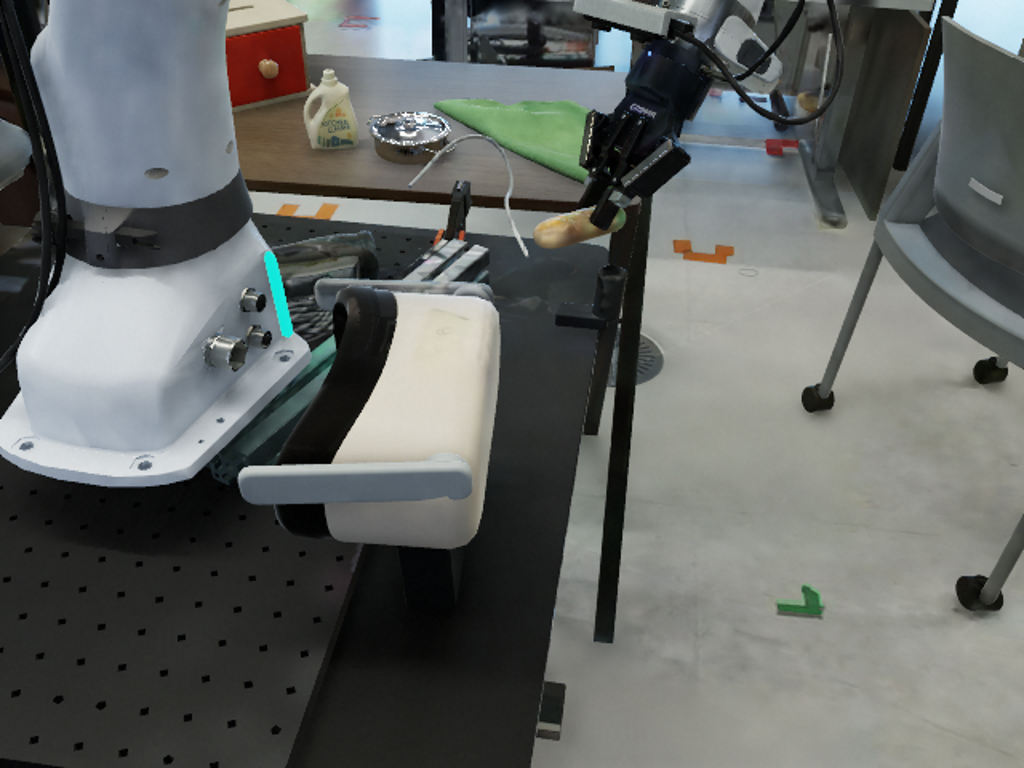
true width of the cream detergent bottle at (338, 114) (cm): 6.1
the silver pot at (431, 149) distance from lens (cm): 111.6
